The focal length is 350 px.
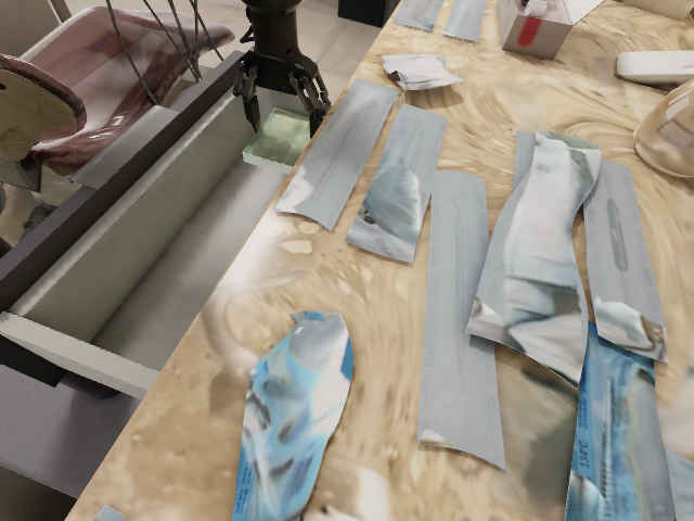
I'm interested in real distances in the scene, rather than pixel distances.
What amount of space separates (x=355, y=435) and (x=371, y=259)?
5.00 inches

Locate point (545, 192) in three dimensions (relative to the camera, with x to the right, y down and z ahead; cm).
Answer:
(18.4, -6.3, 32.8)

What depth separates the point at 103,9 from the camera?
138.4cm

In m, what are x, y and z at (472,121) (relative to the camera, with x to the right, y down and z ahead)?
(0.142, -0.158, 0.403)

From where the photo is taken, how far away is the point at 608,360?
0.247 meters

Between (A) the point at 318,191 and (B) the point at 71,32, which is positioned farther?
(B) the point at 71,32

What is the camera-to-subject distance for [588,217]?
12.83 inches

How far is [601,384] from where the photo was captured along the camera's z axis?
0.784ft

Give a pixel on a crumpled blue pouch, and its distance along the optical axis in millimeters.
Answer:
(288,461), 192 millimeters

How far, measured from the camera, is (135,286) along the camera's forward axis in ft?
1.469

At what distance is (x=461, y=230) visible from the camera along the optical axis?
304 millimetres

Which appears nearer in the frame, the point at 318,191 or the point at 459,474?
the point at 459,474

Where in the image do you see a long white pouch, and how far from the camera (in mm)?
(535, 283), 269 mm

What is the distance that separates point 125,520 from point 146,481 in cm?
1.7

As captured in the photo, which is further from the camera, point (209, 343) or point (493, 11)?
point (493, 11)

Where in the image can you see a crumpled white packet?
(414, 67)

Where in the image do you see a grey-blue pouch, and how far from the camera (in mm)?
[363, 121], 375 mm

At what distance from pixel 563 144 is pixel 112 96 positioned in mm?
1392

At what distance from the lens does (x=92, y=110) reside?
117.7 centimetres

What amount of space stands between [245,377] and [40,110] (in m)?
1.050

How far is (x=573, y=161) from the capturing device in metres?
0.359
